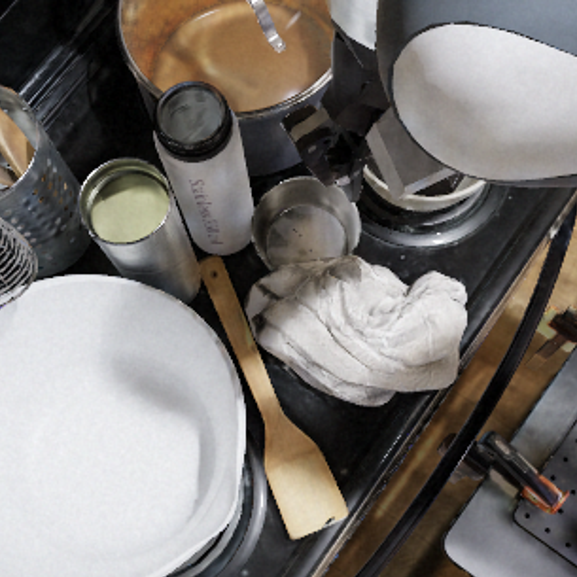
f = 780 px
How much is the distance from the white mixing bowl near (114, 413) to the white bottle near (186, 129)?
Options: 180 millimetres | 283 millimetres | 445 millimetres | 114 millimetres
283 millimetres
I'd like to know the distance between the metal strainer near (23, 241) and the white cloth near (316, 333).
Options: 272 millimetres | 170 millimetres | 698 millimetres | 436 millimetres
272 millimetres
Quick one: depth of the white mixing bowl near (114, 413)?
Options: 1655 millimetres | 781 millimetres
781 millimetres
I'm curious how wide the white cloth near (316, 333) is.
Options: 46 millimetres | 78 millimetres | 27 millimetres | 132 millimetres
132 millimetres
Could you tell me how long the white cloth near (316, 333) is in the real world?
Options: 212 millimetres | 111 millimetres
212 millimetres
